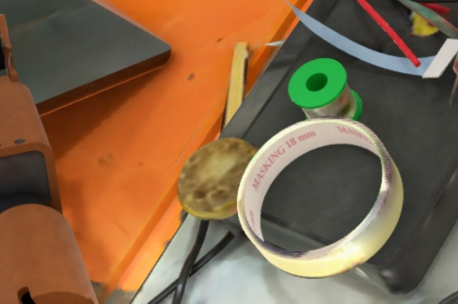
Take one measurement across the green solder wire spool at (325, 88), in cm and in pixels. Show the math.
Physical size ≈ 3.5 cm
Edges: (287, 88), (350, 89)
Size in pixels = √((350 - 287)² + (89 - 88)²) = 63 px
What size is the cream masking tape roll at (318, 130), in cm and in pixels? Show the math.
Physical size ≈ 8.5 cm
Edges: (258, 249), (383, 145)
Size in pixels = √((383 - 258)² + (249 - 145)²) = 163 px
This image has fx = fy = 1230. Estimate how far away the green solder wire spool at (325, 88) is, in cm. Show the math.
Distance from the camera = focal length · physical size / size in pixels = 1230 · 3.5 / 63 = 68.3 cm
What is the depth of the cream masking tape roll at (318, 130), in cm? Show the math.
Distance from the camera = focal length · physical size / size in pixels = 1230 · 8.5 / 163 = 64.1 cm
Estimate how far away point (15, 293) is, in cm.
50.5
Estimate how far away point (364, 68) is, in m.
0.72
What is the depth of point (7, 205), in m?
0.58
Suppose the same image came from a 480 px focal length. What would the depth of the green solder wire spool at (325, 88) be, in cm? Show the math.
Distance from the camera = focal length · physical size / size in pixels = 480 · 3.5 / 63 = 26.7 cm
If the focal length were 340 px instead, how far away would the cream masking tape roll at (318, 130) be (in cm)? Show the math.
Distance from the camera = focal length · physical size / size in pixels = 340 · 8.5 / 163 = 17.7 cm
